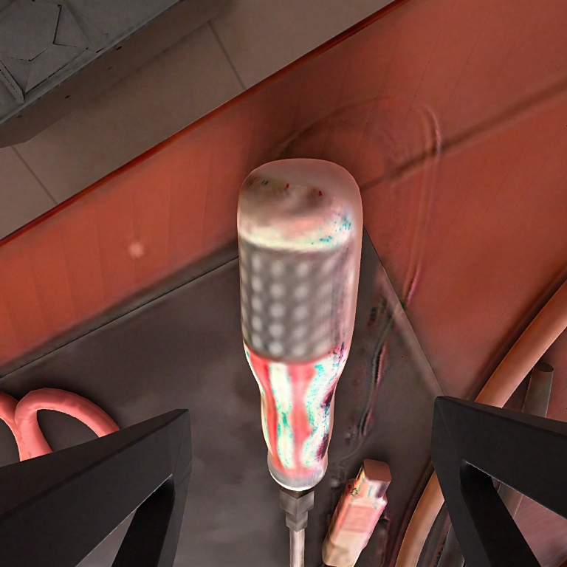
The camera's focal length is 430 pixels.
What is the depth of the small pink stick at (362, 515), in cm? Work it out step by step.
True span ~ 1.8 cm
Edge pixels: (337, 505), (377, 522)
Span in the image = sqrt((377 - 337)**2 + (522 - 505)**2) = 43 px
Distance = focal length * true span / span in the image = 430 * 1.8 / 43 = 18.0 cm
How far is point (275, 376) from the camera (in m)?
0.124
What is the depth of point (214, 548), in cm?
20.9
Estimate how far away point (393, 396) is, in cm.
16.6
